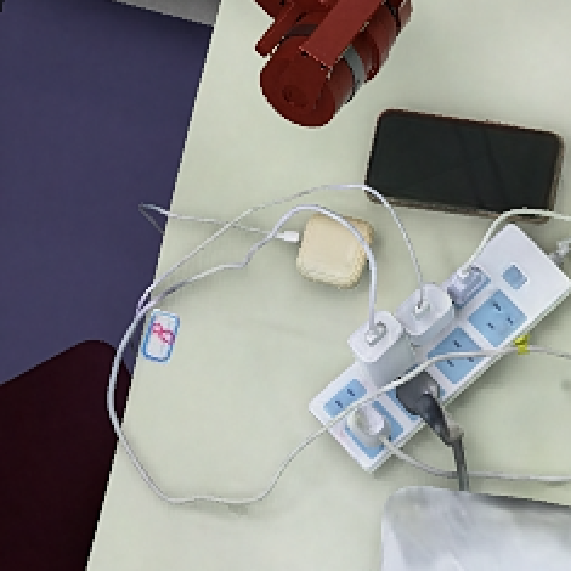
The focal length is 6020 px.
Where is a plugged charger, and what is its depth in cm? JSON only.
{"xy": [372, 353], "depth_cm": 447.5}
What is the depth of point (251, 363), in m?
4.564
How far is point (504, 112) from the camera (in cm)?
461.9
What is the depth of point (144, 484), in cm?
453.7
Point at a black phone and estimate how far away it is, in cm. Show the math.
Location: (438, 159)
Edges: (369, 153), (560, 179)
Size in the image = sqrt((560 - 369)^2 + (179 - 153)^2) = 193 px
Physical size ≈ 14.8 cm
Distance = focal length * physical size / size in the image = 6020 * 14.8 / 193 = 461.6 cm
